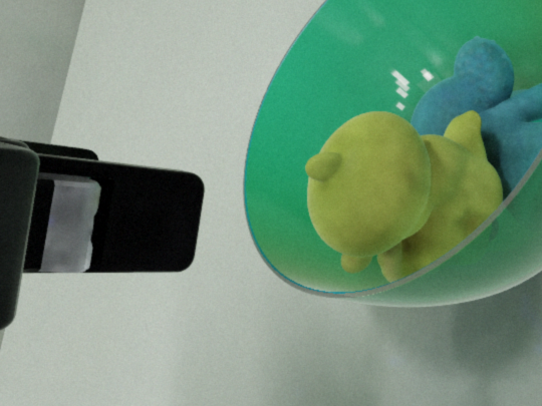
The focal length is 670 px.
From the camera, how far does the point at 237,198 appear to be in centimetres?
43.9

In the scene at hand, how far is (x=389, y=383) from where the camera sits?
28.7cm

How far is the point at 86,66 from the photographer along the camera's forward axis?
77.9cm

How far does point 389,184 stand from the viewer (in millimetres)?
190

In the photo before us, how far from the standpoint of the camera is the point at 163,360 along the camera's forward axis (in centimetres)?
42.8

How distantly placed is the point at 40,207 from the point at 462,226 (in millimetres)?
150

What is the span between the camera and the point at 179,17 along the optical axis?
0.643m

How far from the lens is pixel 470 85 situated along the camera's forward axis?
0.866 ft

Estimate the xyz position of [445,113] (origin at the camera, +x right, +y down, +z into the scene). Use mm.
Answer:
(70, -36, 262)

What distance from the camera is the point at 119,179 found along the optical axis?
0.143 meters

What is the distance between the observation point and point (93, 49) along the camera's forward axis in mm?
787

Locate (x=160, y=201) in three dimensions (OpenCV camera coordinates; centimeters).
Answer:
(-2.2, 0.0, 14.9)

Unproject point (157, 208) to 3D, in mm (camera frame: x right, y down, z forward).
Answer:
(-23, 1, 149)
